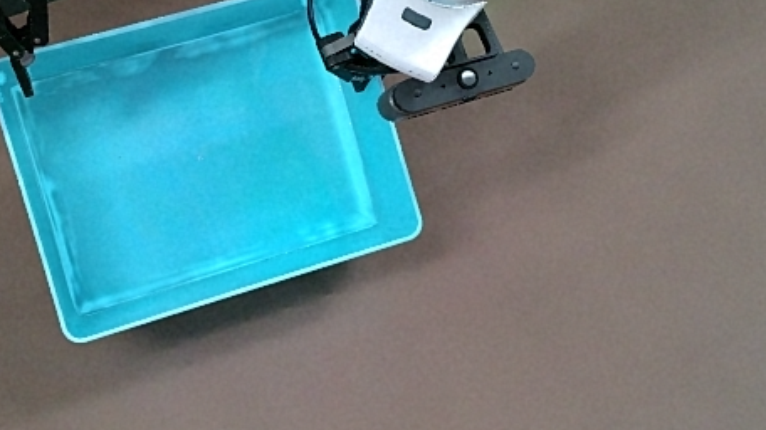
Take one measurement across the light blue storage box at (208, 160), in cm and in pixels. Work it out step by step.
Real span ≈ 24.4 cm
Edges: (165, 16), (247, 290)
Span in pixels = √((247 - 165)² + (290 - 16)²) = 286 px
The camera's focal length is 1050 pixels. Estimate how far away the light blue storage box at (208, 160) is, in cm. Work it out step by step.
Depth = focal length · real span / span in pixels = 1050 · 24.4 / 286 = 89.6 cm
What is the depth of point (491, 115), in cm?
115.4
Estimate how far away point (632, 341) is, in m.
0.979
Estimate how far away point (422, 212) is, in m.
1.076
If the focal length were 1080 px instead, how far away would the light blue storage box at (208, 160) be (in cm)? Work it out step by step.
Depth = focal length · real span / span in pixels = 1080 · 24.4 / 286 = 92.1 cm
